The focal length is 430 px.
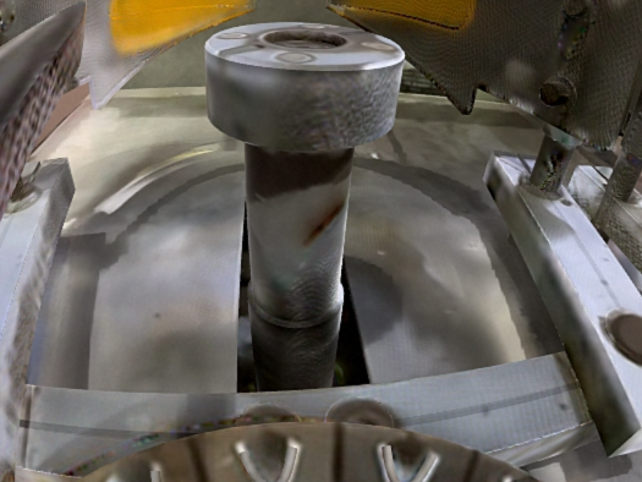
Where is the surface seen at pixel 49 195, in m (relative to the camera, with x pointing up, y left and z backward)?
(0.017, 0.112, -0.151)

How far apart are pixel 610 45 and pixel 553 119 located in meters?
0.041

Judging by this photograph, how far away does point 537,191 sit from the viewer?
6.80 inches

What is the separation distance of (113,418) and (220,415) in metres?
0.031

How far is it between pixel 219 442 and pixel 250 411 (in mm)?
24

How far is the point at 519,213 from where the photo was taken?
6.68 inches

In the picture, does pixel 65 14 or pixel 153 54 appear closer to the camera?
pixel 65 14

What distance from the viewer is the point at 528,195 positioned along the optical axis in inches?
6.66

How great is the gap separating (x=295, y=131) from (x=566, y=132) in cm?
12.1

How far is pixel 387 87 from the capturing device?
9.7 cm

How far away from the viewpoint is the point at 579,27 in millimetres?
127

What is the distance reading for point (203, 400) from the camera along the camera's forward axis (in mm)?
110

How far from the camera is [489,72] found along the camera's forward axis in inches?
6.76

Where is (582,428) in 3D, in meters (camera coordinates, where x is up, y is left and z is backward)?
(-0.060, -0.079, -0.105)

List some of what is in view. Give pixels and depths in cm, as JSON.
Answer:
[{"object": "spindle post", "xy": [300, 186], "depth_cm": 11.5}]

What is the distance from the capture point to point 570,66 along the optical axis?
5.37 inches

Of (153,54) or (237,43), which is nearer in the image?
(237,43)

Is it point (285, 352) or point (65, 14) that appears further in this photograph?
point (285, 352)
